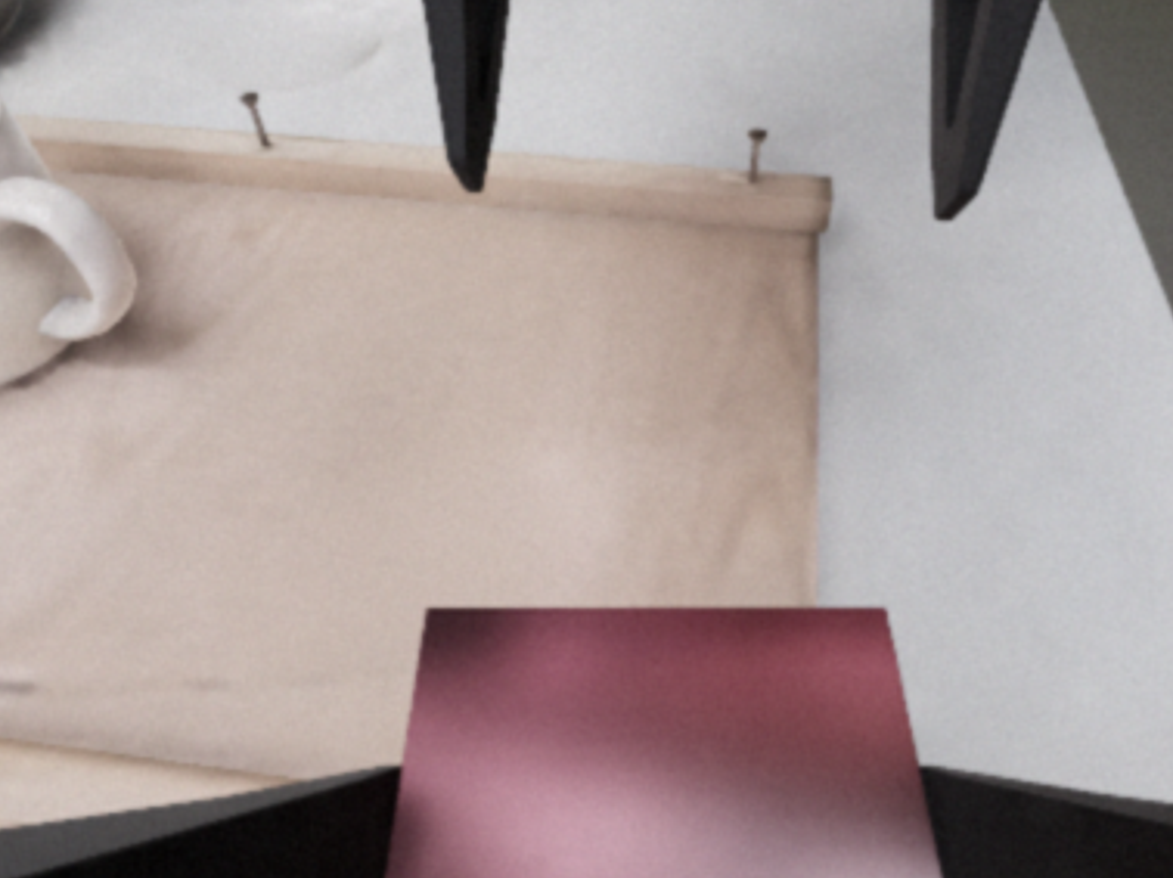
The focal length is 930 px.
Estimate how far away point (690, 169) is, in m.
0.386
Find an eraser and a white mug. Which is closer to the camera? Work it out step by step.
Eraser: pixel (702, 786), depth ≈ 10.2 cm
White mug: pixel (7, 262), depth ≈ 29.8 cm
Comparison: 10.2 < 29.8
Closer: eraser
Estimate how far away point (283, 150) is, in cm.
39.5
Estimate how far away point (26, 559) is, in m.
0.283
